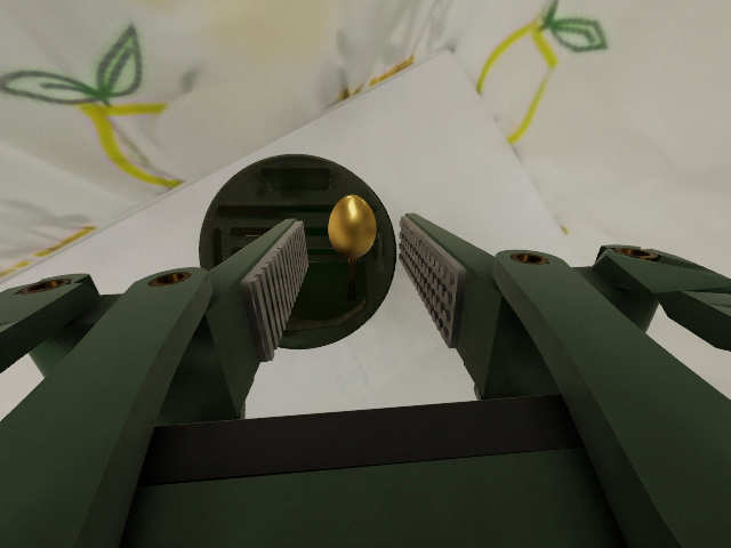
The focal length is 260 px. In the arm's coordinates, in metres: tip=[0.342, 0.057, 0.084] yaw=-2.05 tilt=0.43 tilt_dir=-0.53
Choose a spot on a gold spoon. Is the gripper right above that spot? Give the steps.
Gold spoon: pixel (353, 231)
Going straight down, the gripper lands at: (351, 251)
Error right in the picture ≈ 0.002 m
Error up in the picture ≈ 0.010 m
Picture right, in the arm's axes = (cos(yaw), sin(yaw)) = (cos(-2.05), sin(-2.05)) = (-0.461, -0.887)
Picture up, in the arm's axes = (-sin(yaw), cos(yaw)) = (0.887, -0.461)
Move = error right × picture right + error up × picture up = 0.002 × (-0.461, -0.887) + 0.010 × (0.887, -0.461) = (0.008, -0.006) m
Target = tip + move = (0.342, 0.057) + (0.008, -0.006) = (0.350, 0.051) m
Distance to move = √(0.008² + (-0.006)²) = 0.010 m
Lined up (within 0.02 m)? 0.010 < 0.02, so yes
